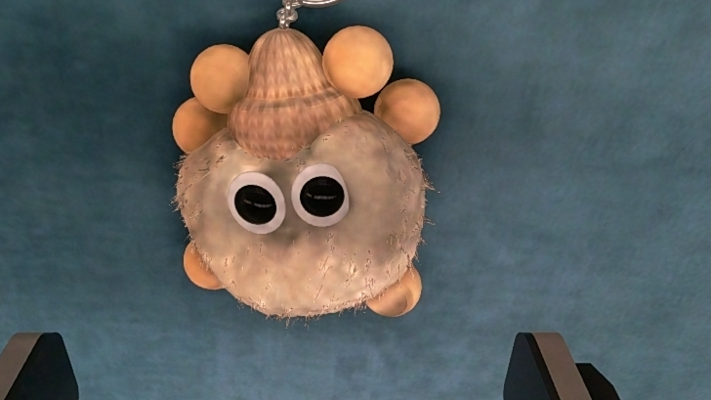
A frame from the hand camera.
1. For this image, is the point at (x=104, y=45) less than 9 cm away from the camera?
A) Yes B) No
B
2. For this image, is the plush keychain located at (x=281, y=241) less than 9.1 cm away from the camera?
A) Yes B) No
B
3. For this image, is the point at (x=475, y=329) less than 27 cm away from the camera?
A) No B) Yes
B
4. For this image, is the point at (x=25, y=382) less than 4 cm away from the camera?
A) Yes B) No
B
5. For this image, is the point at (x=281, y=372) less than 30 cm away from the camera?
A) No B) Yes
B
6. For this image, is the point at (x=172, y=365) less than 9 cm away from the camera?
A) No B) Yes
A
